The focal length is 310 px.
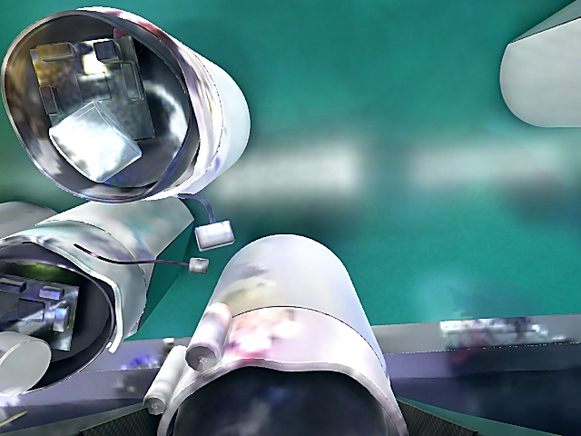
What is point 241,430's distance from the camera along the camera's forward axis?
0.279 feet

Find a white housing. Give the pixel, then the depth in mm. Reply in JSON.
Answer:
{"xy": [276, 305], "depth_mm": 117}

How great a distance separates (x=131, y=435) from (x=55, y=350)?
4.81 inches

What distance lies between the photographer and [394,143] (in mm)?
256

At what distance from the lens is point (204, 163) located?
14.9 centimetres

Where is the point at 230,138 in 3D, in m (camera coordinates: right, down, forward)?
(-0.034, -0.044, 0.173)

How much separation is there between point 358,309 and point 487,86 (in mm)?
214

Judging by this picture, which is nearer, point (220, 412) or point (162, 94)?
point (220, 412)

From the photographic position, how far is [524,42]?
21.7 centimetres

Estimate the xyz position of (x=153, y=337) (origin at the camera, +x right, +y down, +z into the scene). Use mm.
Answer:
(-135, 118, 308)

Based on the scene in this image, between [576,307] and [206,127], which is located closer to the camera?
[206,127]

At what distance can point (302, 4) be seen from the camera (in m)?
0.227

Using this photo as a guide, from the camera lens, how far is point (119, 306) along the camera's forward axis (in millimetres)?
163

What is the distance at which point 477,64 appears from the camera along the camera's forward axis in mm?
239

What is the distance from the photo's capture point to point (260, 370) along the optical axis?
9.6cm

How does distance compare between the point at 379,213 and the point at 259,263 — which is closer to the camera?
the point at 259,263

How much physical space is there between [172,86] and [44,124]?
6.2 centimetres

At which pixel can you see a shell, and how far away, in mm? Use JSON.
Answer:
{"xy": [140, 110], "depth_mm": 127}

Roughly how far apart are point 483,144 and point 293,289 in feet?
0.723
